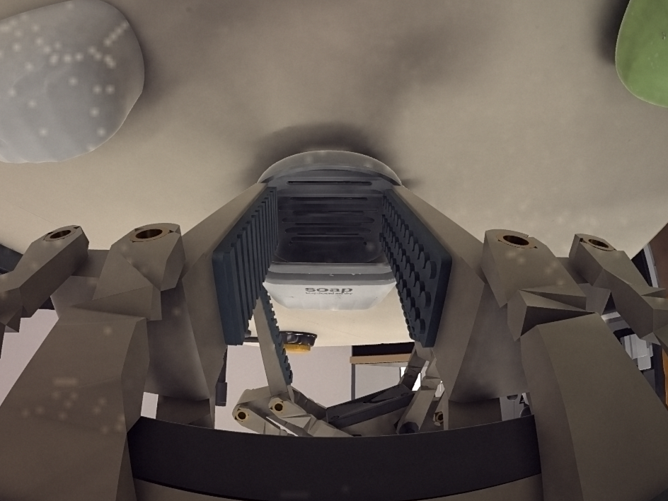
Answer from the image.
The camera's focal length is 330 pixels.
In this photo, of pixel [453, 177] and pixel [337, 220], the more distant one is pixel [337, 220].
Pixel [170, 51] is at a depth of 6.9 cm.
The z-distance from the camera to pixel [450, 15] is 6.2 cm.
